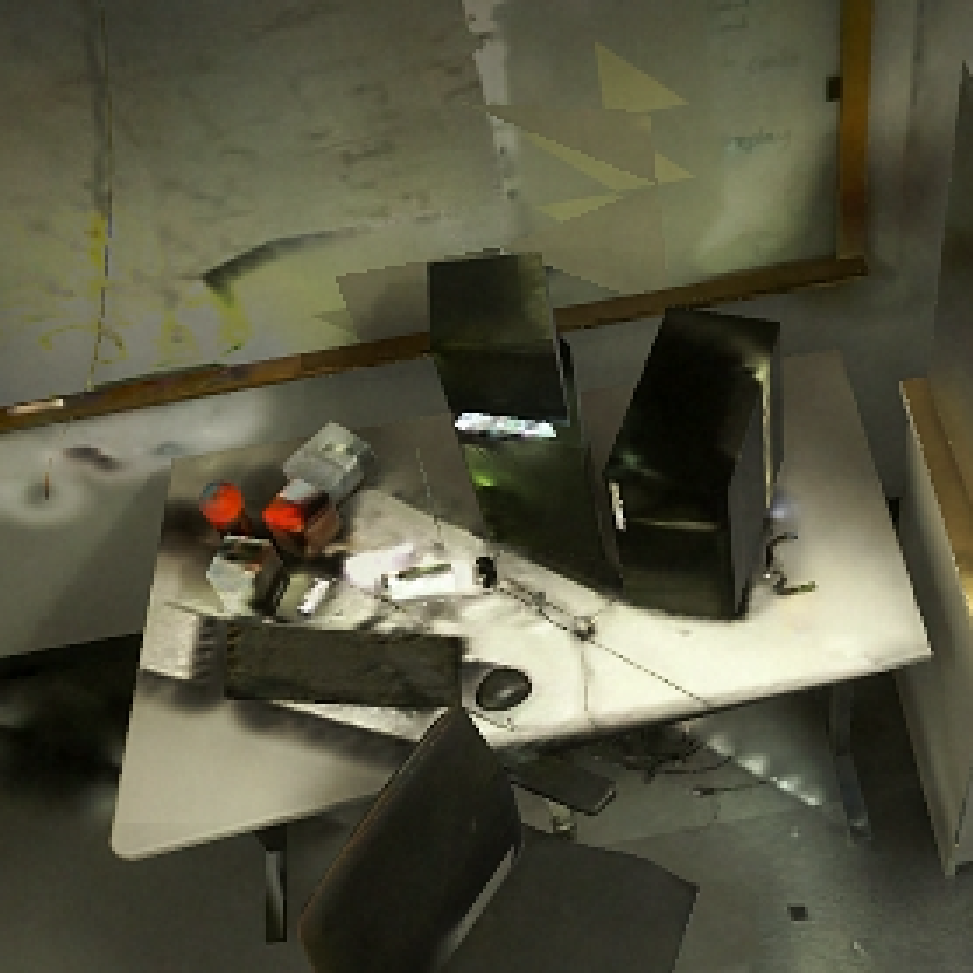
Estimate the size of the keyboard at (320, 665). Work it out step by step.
Real size ≈ 42.7 cm
Endpoints: (228, 661), (461, 673)
Size in pixels = √((461 - 228)² + (673 - 661)²) = 233 px
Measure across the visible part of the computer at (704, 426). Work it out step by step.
Real size ≈ 52.7 cm
Endpoints: (651, 605), (738, 315)
Size in pixels = √((738 - 651)² + (605 - 315)²) = 303 px
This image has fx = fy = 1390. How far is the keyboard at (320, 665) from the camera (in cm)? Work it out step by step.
Depth = focal length · real size / size in pixels = 1390 · 42.7 / 233 = 254.7 cm
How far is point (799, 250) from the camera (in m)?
2.638
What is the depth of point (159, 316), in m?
2.525
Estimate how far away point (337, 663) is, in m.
2.455
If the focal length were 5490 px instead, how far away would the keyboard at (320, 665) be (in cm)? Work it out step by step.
Depth = focal length · real size / size in pixels = 5490 · 42.7 / 233 = 1006.1 cm
